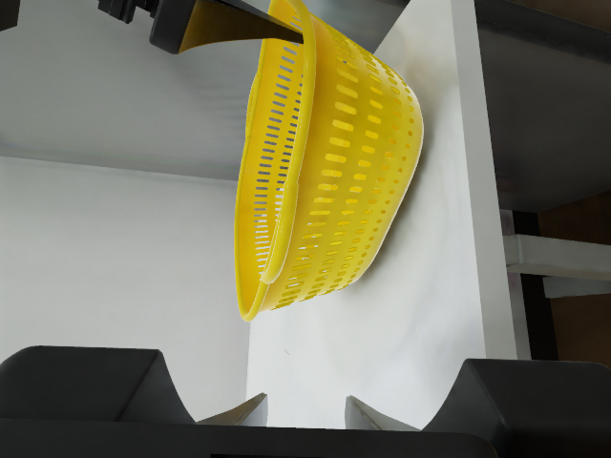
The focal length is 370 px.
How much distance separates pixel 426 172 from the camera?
8.32 inches

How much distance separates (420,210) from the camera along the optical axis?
213mm

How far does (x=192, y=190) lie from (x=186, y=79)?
0.343 meters

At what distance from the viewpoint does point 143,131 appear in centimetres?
56.1

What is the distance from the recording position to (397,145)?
7.60 inches

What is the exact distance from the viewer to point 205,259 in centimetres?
73.4

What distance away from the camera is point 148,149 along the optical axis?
2.031ft

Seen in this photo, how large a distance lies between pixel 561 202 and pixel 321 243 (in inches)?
36.58

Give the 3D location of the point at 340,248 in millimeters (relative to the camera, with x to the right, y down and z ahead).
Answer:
(20, 12, 219)

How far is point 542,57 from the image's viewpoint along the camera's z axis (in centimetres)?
41.0

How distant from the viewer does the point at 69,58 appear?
16.06 inches

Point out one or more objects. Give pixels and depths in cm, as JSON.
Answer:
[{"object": "yellow plastic basket", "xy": [352, 217], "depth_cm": 20.7}]

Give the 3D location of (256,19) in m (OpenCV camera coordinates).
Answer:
(-0.024, -0.101, 0.179)

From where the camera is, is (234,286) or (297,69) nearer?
(297,69)

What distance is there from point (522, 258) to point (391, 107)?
1.488 ft

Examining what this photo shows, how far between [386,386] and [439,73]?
0.187 meters

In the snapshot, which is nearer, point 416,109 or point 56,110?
point 416,109

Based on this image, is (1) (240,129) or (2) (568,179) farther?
(2) (568,179)
